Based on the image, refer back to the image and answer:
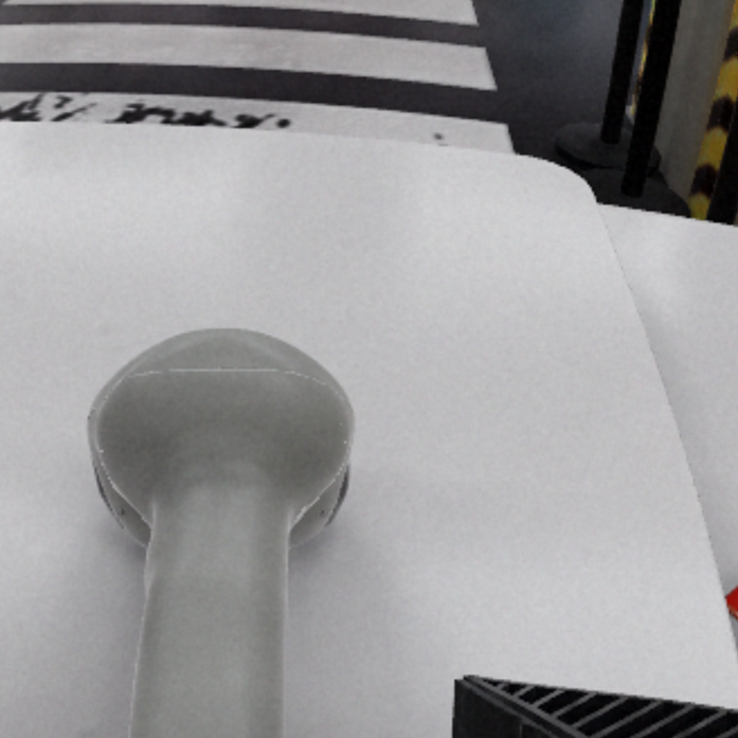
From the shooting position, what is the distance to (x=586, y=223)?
1.418ft

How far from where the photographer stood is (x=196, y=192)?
1.387ft

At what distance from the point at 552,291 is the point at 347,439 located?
20.9cm

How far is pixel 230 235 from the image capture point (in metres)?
0.390

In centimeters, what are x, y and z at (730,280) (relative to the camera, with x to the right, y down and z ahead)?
(22.0, -5.5, 49.4)

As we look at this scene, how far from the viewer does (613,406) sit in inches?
12.36

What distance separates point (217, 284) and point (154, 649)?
22.7 cm

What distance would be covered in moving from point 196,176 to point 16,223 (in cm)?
9.8

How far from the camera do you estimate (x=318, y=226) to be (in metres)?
0.403

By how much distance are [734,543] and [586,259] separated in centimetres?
14.9

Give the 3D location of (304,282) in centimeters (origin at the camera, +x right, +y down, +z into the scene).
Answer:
(-2.7, -3.6, 36.2)

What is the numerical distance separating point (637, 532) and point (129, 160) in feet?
1.079

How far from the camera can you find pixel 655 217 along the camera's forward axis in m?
0.551

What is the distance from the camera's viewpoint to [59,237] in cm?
37.9

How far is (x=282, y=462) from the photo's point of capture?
0.179 m

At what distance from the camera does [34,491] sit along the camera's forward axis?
0.252 metres

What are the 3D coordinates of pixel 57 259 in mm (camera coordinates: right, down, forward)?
(-137, -49, 362)
